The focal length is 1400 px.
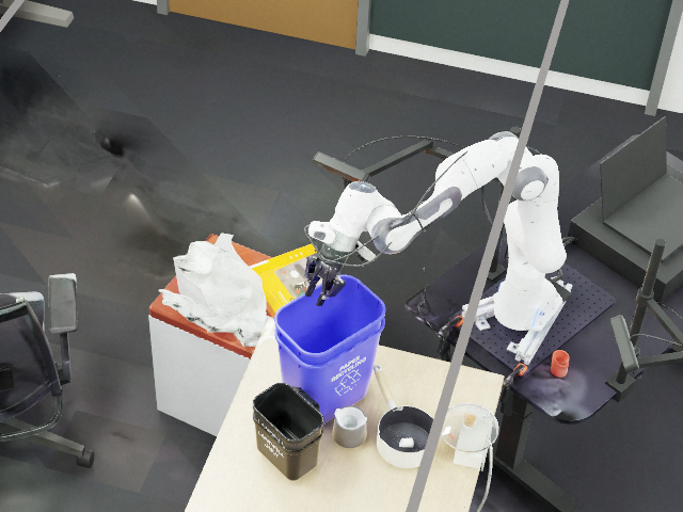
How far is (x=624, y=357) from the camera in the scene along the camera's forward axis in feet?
11.746

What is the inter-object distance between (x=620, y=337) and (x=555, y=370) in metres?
0.555

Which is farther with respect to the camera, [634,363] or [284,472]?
[284,472]

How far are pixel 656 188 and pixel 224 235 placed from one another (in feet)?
4.677

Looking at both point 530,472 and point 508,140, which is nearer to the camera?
point 508,140

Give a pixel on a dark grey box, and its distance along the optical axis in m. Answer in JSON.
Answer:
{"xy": [609, 244], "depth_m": 4.440}

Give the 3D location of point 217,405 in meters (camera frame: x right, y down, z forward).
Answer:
(-0.418, 0.504, 4.709)

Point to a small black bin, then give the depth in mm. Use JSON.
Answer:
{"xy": [296, 466], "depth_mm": 3776}

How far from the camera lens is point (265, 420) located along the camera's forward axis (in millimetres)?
3731

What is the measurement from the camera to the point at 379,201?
3654mm

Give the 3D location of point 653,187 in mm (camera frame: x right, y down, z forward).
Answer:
(1028, -227, 4607)

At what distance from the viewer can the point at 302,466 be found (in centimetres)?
379.6

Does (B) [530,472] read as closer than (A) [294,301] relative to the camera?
No

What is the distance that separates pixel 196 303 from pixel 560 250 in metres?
1.169

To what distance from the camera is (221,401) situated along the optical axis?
4679 millimetres

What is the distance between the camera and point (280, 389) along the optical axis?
3.830m

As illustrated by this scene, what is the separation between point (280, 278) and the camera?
4564mm

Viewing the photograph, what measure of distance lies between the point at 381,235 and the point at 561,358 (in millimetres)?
887

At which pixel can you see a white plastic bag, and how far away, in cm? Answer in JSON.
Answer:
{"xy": [215, 307], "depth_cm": 435.3}

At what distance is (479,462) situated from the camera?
3.872m
